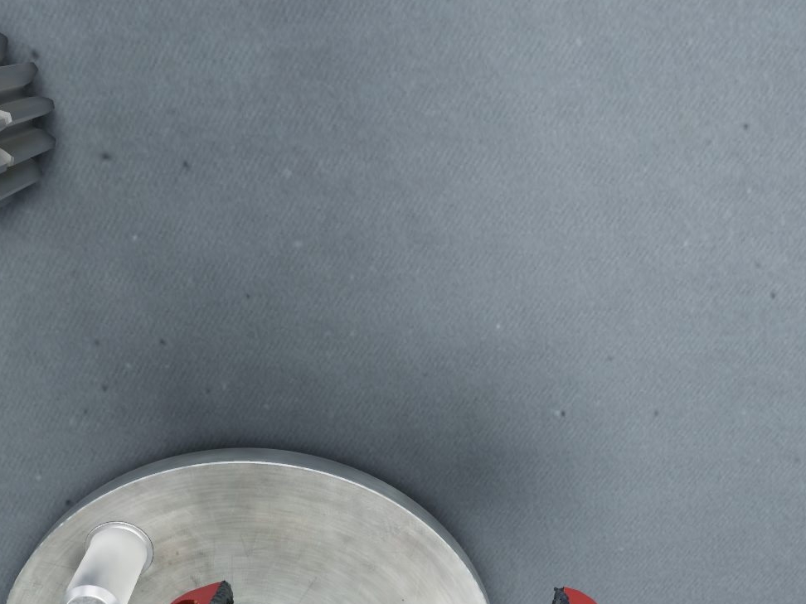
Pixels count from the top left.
Question: Is the gripper pointing at the spot at pixel (94, 138) tightly enough, meaning within 2 inches?
Answer: No

Question: sideways offset the spot at pixel (139, 422) vs gripper
Answer: 2.6 inches left, roughly.

Question: Would the gripper still be short of the spot at pixel (94, 138) after advancing 4 inches in the direction it points?
Answer: No

Question: The spot at pixel (308, 435): nearer than 1 inch to the end effector's fingertips?
Answer: No

Question: Is the gripper going to be short of the spot at pixel (139, 422) even after moving 4 inches in the direction it points?
Answer: No

Question: Check the wrist cam and decide if the hand goes up or down to aim at the spot at pixel (139, 422).
Answer: The gripper should go up.

